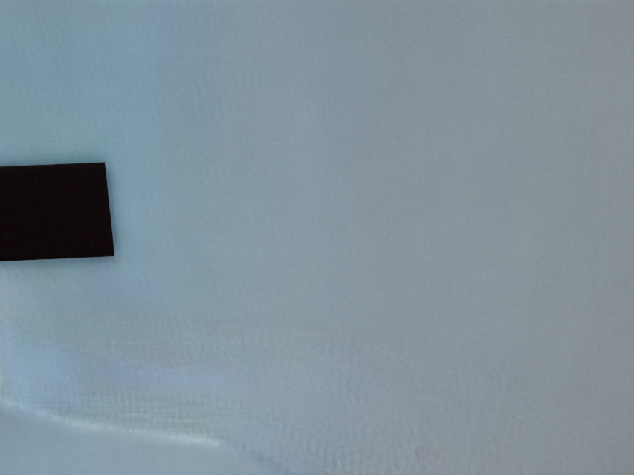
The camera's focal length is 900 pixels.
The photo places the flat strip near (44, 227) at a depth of 0.224 metres.
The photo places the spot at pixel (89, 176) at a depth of 0.220 metres.
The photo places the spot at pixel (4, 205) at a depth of 0.222 metres.
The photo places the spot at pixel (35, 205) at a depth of 0.222 metres.
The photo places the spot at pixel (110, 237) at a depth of 0.225 metres.
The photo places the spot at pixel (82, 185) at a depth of 0.221 metres.
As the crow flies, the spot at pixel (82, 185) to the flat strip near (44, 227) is 0.015 metres.
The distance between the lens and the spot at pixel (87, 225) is 0.224 metres.
